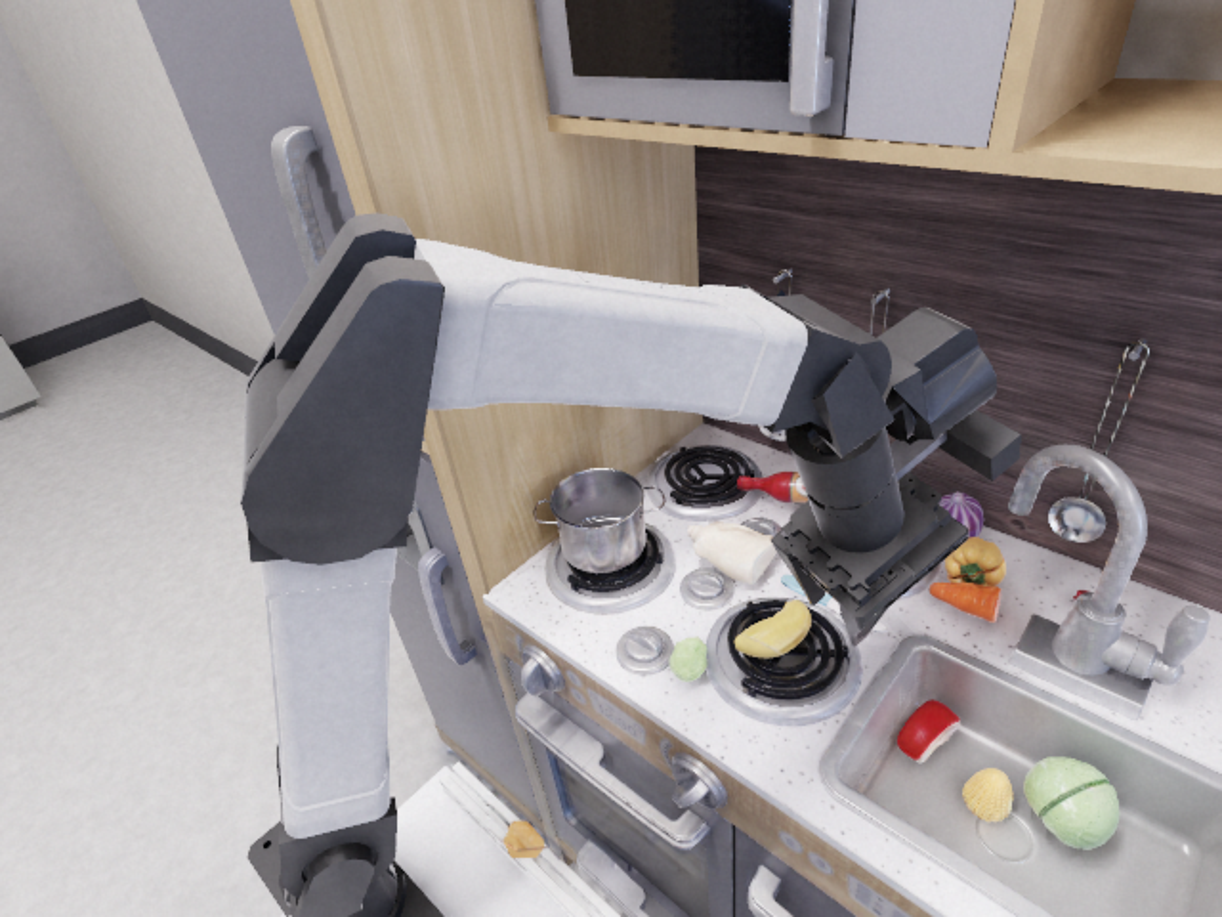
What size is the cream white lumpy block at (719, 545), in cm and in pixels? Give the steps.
Actual size: about 8.8 cm
Edges: (687, 534), (769, 563)
Size in the image = sqrt((769 - 687)^2 + (563 - 534)^2) = 87 px
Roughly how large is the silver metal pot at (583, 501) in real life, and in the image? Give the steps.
Actual size: about 10.8 cm
Edges: (570, 565), (616, 470)
Size in the image = sqrt((616 - 570)^2 + (565 - 470)^2) = 106 px
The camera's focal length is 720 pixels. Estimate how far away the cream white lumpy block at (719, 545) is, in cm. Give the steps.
Distance = focal length * actual size / size in the image = 720 * 8.8 / 87 = 72.8 cm
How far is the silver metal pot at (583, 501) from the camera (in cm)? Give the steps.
Distance = focal length * actual size / size in the image = 720 * 10.8 / 106 = 73.4 cm
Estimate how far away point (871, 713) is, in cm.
58.6
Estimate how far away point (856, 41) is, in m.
0.412
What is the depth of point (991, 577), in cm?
65.1
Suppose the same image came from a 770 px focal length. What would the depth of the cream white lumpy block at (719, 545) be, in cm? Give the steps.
Distance = focal length * actual size / size in the image = 770 * 8.8 / 87 = 77.9 cm
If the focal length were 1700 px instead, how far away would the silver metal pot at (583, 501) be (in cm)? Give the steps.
Distance = focal length * actual size / size in the image = 1700 * 10.8 / 106 = 173.2 cm
